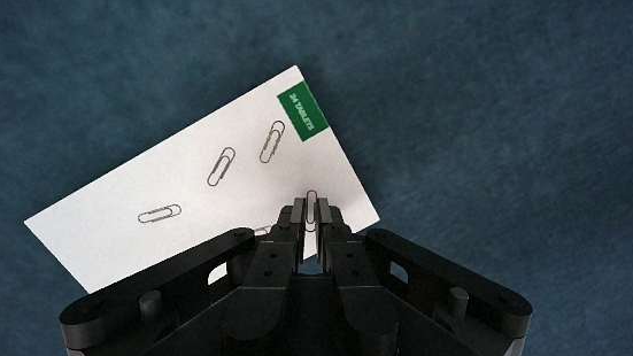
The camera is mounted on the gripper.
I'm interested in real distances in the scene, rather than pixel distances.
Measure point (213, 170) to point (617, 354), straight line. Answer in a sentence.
As the crow flies, point (213, 170) to point (617, 354) is 15.6 in.

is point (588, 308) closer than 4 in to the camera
nope

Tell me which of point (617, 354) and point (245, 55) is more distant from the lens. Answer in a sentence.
Between point (617, 354) and point (245, 55), the greater distance from the camera belongs to point (617, 354).

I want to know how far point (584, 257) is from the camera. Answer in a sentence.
Along the camera's viewing axis, point (584, 257) is 8.3 in out.

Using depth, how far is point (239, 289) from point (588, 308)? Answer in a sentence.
As the crow flies, point (239, 289) to point (588, 308) is 12.5 in.

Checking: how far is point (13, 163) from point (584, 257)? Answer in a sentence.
The estimated distance from point (584, 257) to point (13, 163) is 17.1 in.

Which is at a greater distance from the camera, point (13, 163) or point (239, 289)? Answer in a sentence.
Of point (13, 163) and point (239, 289), the one with the larger depth is point (13, 163).

